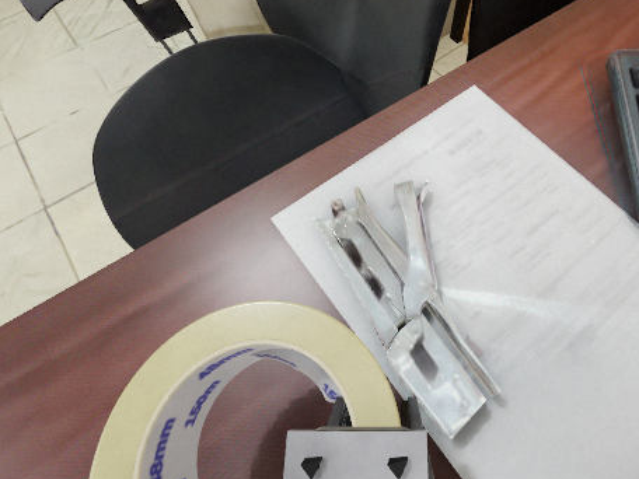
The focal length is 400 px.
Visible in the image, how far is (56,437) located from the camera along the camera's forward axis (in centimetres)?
29.5

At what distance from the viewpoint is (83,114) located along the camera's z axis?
1.419 meters

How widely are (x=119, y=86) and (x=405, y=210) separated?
1.455 metres

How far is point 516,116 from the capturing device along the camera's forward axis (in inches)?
12.64

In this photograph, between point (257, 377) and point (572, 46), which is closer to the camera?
point (257, 377)

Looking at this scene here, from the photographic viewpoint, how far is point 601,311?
25.3cm

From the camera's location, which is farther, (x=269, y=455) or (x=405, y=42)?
(x=405, y=42)

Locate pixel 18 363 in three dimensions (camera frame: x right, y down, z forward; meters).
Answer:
(-0.190, 0.077, 0.318)

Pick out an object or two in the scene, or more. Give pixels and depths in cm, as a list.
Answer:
- silver stapler (355, 248): 28.7 cm

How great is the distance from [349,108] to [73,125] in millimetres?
1081

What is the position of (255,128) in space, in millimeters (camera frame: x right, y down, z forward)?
(-102, -200, 713)

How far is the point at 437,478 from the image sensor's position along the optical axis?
0.245 meters

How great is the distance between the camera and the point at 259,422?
0.903 feet

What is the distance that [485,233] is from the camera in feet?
0.943

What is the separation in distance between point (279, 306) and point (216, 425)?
14.2cm

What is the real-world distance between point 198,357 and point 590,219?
28.0 cm

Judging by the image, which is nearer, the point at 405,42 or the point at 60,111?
the point at 405,42

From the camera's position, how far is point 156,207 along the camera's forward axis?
0.687m
